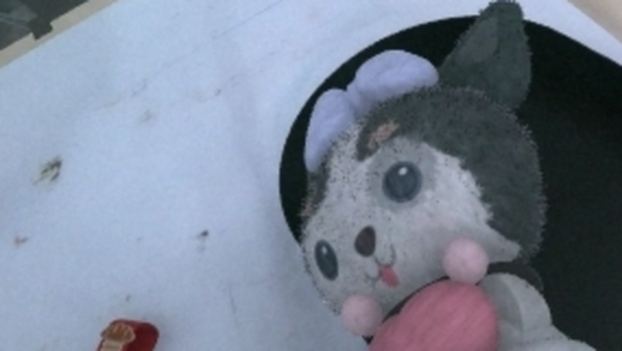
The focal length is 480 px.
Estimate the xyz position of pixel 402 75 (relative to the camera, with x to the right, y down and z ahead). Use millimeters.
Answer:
(23, -24, 119)

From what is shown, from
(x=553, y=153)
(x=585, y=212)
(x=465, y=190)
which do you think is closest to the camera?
(x=465, y=190)

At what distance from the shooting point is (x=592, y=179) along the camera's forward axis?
19.1cm

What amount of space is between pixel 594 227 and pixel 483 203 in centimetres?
12.3

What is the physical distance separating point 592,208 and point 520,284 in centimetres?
13.0

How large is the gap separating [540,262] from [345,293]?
11.4 centimetres

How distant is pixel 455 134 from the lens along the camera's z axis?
97mm

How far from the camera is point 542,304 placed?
0.081m

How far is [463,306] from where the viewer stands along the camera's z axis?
0.250ft

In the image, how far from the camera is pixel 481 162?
0.306 ft

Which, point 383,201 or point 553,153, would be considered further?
point 553,153

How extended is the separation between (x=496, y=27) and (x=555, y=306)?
0.109 metres

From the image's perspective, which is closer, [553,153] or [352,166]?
[352,166]

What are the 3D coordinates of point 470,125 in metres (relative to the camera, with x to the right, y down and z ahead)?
(0.033, -0.011, 0.097)

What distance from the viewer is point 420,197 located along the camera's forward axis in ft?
0.305

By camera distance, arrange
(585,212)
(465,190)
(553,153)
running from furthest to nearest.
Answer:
(553,153)
(585,212)
(465,190)

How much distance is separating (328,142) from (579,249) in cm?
11.9

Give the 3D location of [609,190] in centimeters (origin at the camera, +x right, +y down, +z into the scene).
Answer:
(12.9, 0.4, 18.4)

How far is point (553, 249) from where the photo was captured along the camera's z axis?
18.2 cm

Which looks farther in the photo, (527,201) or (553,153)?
(553,153)

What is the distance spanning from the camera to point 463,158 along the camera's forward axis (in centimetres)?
9.3

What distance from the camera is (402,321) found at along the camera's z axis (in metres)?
0.082

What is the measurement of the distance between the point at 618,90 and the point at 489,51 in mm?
112
